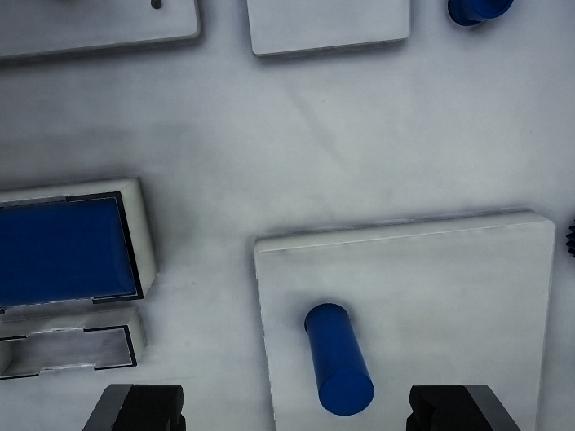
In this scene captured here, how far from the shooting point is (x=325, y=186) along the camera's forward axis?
0.15 meters

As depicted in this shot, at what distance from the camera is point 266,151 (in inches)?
5.73

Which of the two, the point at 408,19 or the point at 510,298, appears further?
the point at 510,298

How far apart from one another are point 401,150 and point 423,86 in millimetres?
23

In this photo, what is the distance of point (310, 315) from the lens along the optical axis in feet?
0.50

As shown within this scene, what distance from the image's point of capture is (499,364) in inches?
6.46

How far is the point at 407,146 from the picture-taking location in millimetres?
148

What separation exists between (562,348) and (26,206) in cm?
21.4

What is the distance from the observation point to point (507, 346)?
0.16m

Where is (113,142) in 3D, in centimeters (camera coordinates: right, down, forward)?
(-6.1, -2.6, 14.2)

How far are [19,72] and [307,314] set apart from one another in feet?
0.42

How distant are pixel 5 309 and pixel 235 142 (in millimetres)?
98

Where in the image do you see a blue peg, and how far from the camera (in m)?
[331,334], 0.135 m

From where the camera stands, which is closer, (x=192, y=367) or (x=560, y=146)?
(x=560, y=146)

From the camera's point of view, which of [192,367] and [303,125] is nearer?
[303,125]

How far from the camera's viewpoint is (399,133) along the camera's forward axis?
0.480 ft

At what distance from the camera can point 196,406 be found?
179mm

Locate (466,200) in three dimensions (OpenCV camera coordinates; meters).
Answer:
(0.066, -0.006, 0.156)
